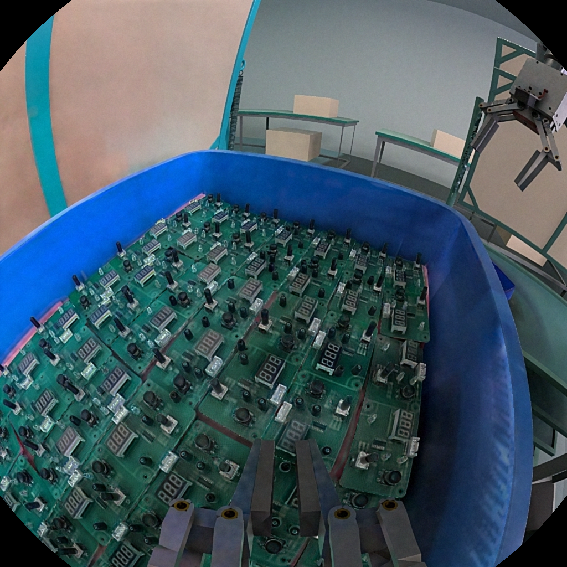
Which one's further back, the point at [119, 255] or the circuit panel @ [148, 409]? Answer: the point at [119, 255]
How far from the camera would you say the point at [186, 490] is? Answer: Roughly 4.2 in from the viewpoint.
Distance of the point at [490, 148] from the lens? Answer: It's roughly 19.9 in from the lens.
